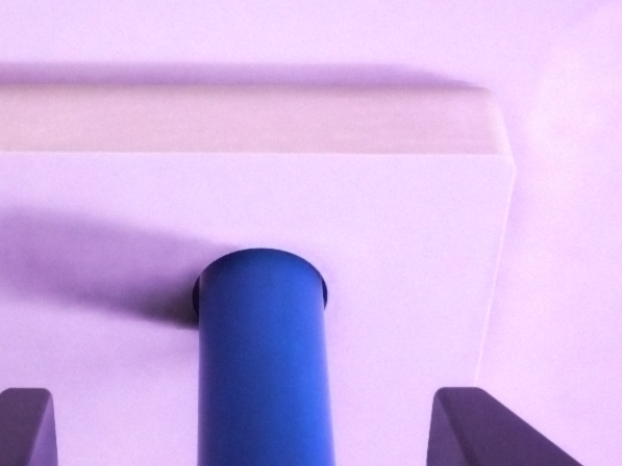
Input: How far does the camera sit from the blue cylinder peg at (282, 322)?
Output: 17.0 cm
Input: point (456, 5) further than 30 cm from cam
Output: no
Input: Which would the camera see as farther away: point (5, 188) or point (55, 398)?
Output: point (55, 398)
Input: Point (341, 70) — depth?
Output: 17.7 cm
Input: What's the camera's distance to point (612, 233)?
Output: 19.8 cm
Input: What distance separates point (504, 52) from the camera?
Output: 17.7 cm
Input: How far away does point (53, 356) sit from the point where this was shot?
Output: 18.9 cm
